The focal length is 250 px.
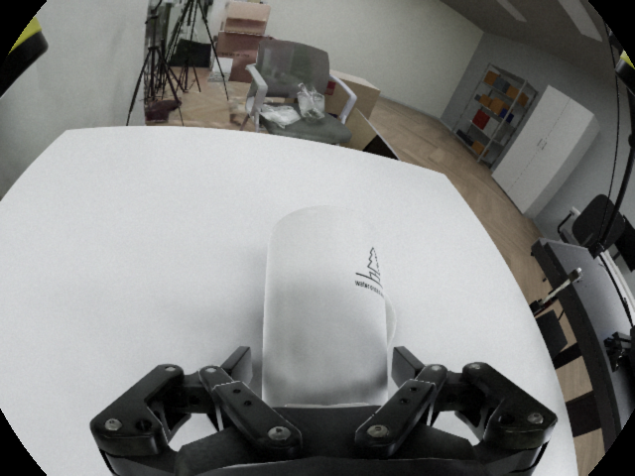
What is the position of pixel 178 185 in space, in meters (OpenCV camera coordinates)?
(-0.159, -0.060, 0.249)

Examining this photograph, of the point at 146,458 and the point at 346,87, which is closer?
the point at 146,458

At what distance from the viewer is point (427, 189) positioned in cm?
41.2

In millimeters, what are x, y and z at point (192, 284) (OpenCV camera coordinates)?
(-101, 37, 181)

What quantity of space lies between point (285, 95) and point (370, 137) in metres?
0.572

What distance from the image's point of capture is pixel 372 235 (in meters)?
0.161

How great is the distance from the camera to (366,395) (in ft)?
0.320

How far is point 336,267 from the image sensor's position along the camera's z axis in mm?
132

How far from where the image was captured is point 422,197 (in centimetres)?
38.4

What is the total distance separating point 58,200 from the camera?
177 millimetres

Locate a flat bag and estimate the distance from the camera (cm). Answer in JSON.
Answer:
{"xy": [268, 112], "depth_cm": 110.6}

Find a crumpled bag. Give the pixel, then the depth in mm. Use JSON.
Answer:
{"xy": [309, 106], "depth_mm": 1170}

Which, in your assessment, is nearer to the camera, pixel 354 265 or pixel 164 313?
pixel 354 265

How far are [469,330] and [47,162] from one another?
0.624 m

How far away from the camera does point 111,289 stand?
5.95 inches

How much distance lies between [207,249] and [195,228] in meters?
0.029

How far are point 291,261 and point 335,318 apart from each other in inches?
1.68

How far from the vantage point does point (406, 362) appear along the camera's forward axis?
0.112 m
